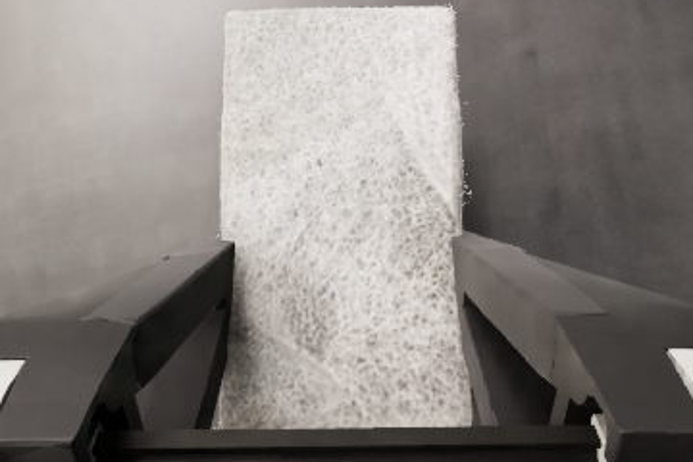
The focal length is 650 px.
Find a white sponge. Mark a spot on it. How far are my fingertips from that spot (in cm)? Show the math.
Where the fingertips would meet: at (343, 248), depth ≈ 16.3 cm
White sponge: at (387, 170), depth ≈ 15.3 cm
Forward = object depth − fingertip depth = 15.3 − 16.3 = -1.0 cm
Right of the fingertips ≈ 1.0 cm
Down from the fingertips ≈ -1.9 cm
Total distance = √(forward² + right² + down²) = √((-1.0)² + 1.0² + (-1.9)²) = 2.4 cm
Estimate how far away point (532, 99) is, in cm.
21.2
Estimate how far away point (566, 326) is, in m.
0.090
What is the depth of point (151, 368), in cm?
9.9
